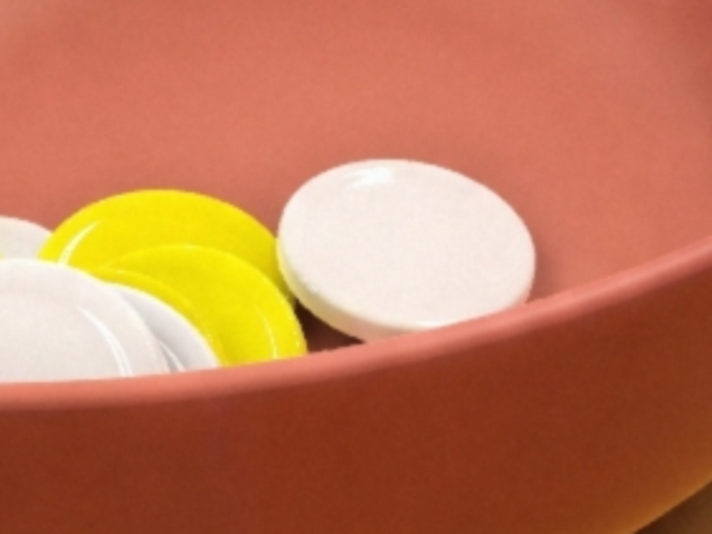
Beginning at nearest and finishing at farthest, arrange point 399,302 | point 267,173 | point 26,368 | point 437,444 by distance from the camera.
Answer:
1. point 437,444
2. point 26,368
3. point 399,302
4. point 267,173

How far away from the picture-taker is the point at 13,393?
95mm

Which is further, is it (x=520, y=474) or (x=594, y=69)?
(x=594, y=69)

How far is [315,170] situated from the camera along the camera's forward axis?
0.208 metres

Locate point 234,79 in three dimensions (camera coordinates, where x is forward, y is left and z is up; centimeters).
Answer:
(22.3, 1.6, 2.5)

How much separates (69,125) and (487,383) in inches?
5.02

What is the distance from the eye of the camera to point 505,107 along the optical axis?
0.705ft

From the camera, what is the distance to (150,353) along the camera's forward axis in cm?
13.5

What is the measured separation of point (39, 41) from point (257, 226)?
2.22 inches

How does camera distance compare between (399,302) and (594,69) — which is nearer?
(399,302)

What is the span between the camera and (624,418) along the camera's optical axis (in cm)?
11.1

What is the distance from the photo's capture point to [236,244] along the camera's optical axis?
190 mm

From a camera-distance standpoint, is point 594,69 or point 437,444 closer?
point 437,444

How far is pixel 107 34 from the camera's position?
0.231m

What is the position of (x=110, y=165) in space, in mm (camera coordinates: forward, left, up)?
(210, 31, 13)

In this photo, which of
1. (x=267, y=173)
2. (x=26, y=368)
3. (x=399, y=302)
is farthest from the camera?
(x=267, y=173)

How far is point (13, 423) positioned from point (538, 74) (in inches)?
5.28

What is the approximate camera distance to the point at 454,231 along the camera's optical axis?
19.1 centimetres

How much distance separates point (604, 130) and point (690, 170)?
1.5cm

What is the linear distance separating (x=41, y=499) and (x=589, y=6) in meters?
0.137

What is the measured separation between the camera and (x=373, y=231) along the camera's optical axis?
189mm

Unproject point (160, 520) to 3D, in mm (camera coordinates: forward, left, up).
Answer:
(105, 12, -16)

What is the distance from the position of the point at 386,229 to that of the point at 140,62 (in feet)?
0.181
